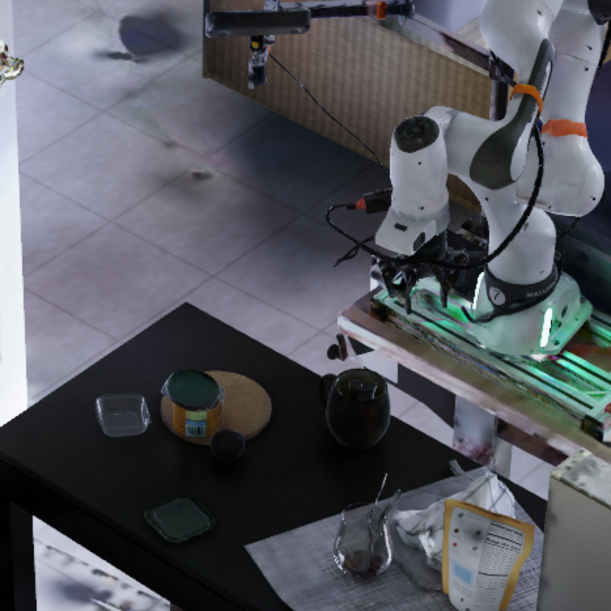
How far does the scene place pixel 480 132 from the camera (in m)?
4.201

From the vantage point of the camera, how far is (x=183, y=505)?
441.4 centimetres

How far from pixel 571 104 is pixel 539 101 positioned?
0.246 m

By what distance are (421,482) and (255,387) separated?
1.149 ft

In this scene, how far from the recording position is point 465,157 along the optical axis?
13.793ft

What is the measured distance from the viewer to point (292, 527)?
14.394 feet

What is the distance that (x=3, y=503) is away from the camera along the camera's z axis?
15.021 ft

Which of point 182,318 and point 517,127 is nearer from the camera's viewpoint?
point 517,127

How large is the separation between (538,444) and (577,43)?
68.9 centimetres

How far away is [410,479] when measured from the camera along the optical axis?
448.7 centimetres

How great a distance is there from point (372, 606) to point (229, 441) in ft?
1.326

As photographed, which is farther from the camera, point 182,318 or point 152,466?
point 182,318

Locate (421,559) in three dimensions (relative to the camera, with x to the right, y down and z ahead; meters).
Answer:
(0.182, 0.397, 4.322)

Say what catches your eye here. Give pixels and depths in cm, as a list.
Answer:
- clear glass bowl (356,561): 424.6 cm
- round green lid (192,382): 454.2 cm
- food tub (187,419): 451.6 cm
- clear plastic container (109,407): 459.7 cm
- green square lid (177,518): 438.9 cm

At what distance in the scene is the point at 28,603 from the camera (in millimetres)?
4735

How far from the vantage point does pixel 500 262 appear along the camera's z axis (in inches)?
181.30

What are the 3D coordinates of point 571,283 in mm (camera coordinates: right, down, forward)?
(455, -38, 4731)
